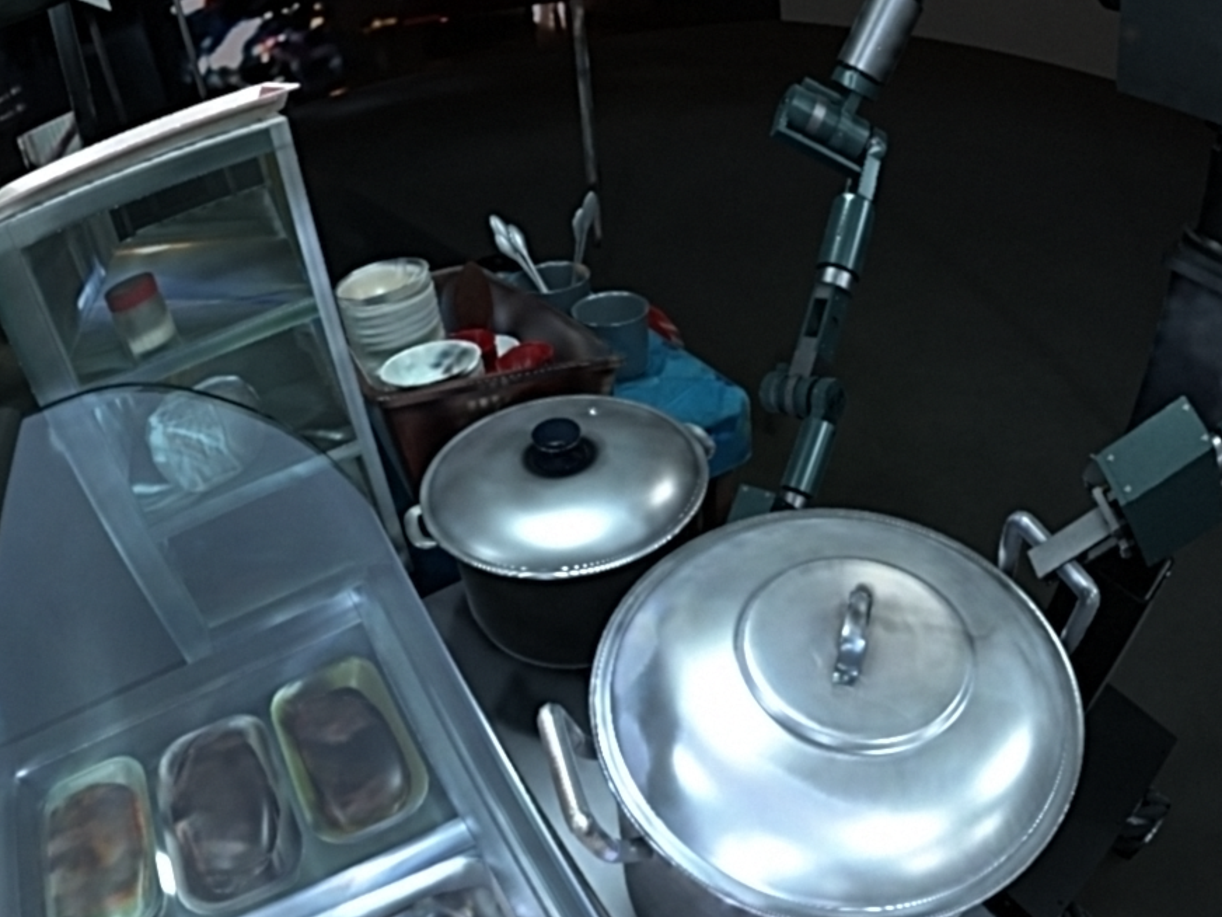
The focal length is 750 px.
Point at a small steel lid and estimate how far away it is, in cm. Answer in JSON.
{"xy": [557, 513], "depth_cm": 79.2}
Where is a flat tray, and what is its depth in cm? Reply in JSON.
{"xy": [229, 115], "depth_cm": 66.4}
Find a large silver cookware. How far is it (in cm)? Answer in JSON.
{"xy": [873, 767], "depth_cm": 40.2}
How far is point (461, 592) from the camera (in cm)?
104.9
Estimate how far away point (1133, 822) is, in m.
1.122
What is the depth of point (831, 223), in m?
0.773
